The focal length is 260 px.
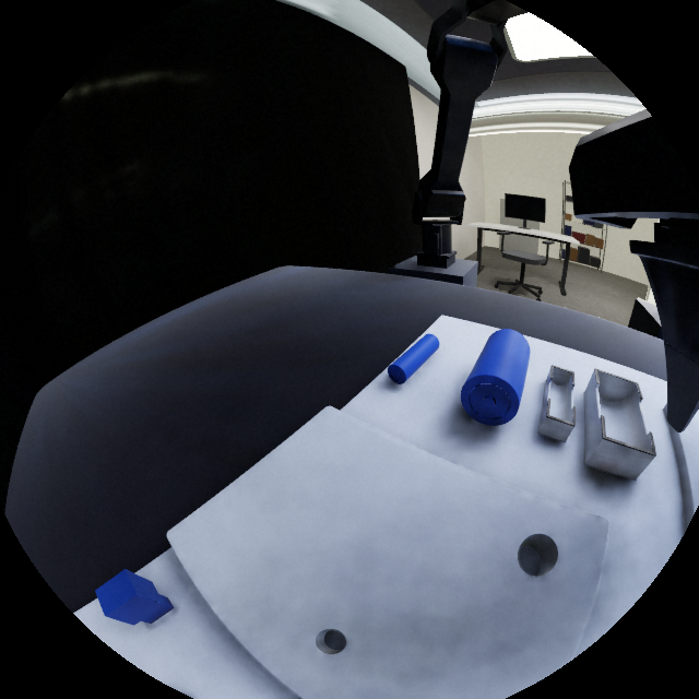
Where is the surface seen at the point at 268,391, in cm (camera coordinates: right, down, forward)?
(-6.0, 3.1, 18.5)

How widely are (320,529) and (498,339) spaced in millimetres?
139

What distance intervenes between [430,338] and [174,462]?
0.195m

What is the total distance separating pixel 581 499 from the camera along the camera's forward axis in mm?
74

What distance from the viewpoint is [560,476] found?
88mm

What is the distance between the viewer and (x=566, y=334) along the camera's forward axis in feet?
0.675

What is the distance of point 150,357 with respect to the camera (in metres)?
0.256

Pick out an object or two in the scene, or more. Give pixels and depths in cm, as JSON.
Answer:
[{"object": "large blue cylinder", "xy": [499, 381], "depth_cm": 11.2}, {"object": "thin blue cylinder", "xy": [414, 364], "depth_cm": 16.6}]

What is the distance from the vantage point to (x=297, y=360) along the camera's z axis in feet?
0.713

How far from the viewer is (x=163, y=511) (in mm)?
98

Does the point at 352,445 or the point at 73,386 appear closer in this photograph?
the point at 352,445

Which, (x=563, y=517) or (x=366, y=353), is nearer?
(x=563, y=517)

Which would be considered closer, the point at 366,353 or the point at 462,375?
the point at 462,375

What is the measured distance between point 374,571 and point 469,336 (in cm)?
19.3

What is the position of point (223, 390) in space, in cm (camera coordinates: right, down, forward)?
(-10.0, 3.2, 19.0)

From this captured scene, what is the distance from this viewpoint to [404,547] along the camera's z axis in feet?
0.229

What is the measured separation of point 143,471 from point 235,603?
0.382 ft

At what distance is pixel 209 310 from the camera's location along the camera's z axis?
14.62 inches
